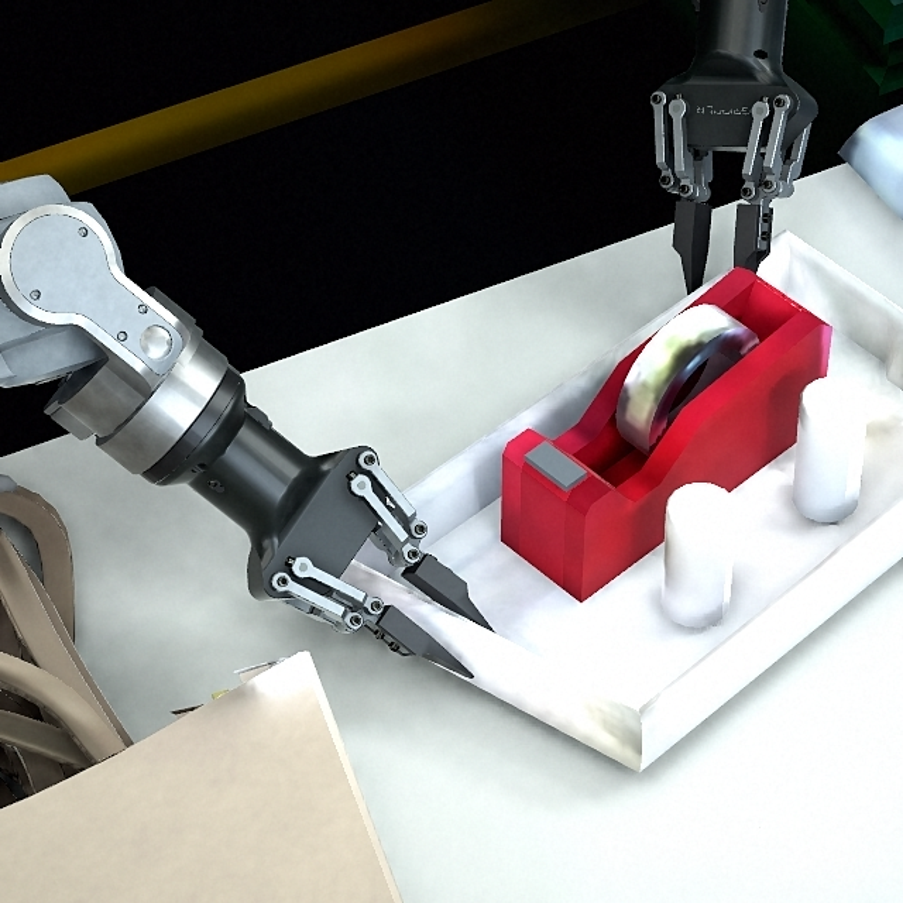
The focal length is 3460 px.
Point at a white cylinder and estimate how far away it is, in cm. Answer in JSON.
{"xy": [828, 452], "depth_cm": 180.2}
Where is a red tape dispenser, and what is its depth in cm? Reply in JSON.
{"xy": [710, 414], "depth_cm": 179.4}
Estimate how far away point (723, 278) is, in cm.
185.1
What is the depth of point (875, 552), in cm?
179.4
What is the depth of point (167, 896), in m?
1.572
